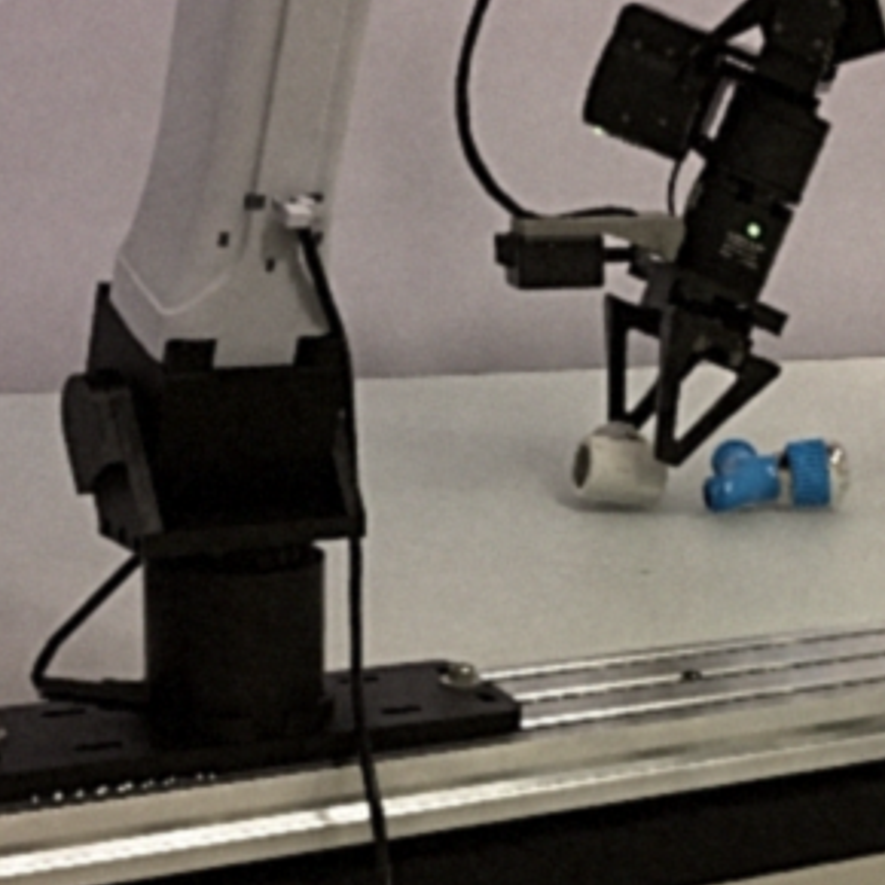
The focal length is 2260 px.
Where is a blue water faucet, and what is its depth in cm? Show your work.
Location: (727, 489)
Edge pixels: (708, 476), (847, 472)
Apparent size = √((847 − 708)² + (476 − 472)²) = 139 px
Actual size ≈ 7.9 cm
Depth = focal length × actual size / apparent size = 2260 × 7.9 / 139 = 128.4 cm
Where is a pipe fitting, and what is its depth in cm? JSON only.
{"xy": [611, 456], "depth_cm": 122.7}
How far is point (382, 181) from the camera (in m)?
1.606
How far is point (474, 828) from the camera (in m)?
0.857
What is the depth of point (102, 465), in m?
0.748
